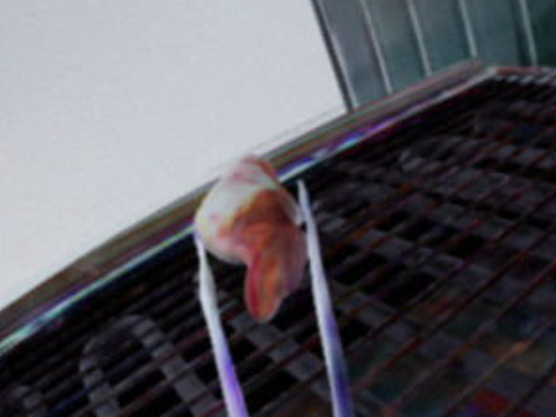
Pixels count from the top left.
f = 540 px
### distance camera the plump tapered food at 250,214
[a] 12 centimetres
[b] 6 centimetres
[c] 48 centimetres
[d] 24 centimetres
[d] 24 centimetres

### distance camera the point at 410,393
[a] 23 centimetres
[b] 16 centimetres
[c] 33 centimetres
[d] 47 centimetres
[b] 16 centimetres

### distance camera the point at 414,269
[a] 22 centimetres
[b] 47 centimetres
[c] 100 centimetres
[d] 10 centimetres
[a] 22 centimetres

### distance camera the point at 515,355
[a] 26 centimetres
[b] 16 centimetres
[c] 9 centimetres
[b] 16 centimetres

